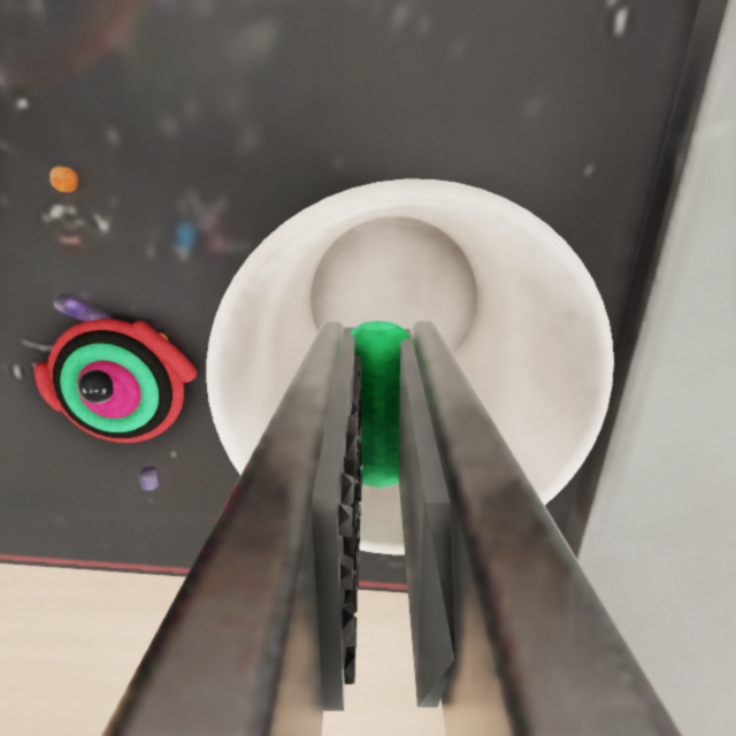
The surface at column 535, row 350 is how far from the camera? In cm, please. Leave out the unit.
10.9
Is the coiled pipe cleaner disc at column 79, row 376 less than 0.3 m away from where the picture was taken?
yes
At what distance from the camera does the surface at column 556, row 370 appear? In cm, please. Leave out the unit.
10.0
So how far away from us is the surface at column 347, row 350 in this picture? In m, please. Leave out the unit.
0.074
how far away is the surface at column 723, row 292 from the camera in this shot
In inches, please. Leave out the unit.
5.4
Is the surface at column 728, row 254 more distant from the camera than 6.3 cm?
yes
